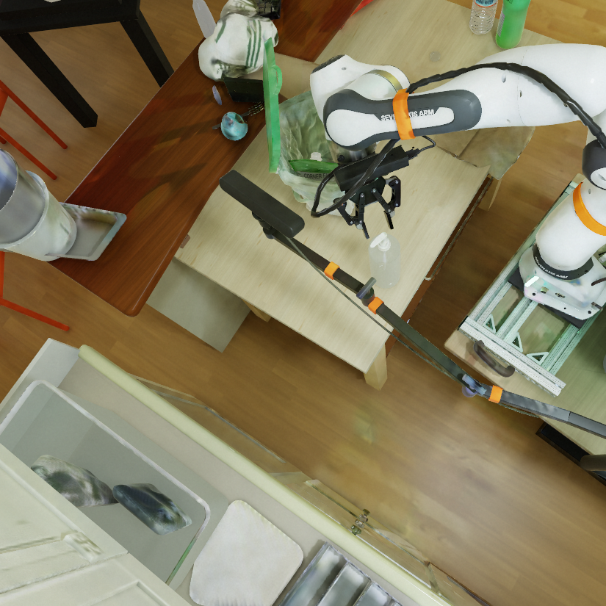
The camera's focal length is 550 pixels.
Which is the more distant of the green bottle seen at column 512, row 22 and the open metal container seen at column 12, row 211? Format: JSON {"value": "green bottle"}
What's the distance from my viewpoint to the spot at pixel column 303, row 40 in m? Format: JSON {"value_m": 1.45}
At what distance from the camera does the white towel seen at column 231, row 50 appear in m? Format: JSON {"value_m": 1.37}
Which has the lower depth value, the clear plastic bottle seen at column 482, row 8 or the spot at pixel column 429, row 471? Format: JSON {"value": "clear plastic bottle seen at column 482, row 8"}
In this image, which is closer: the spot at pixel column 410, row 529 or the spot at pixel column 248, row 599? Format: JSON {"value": "spot at pixel column 248, row 599"}
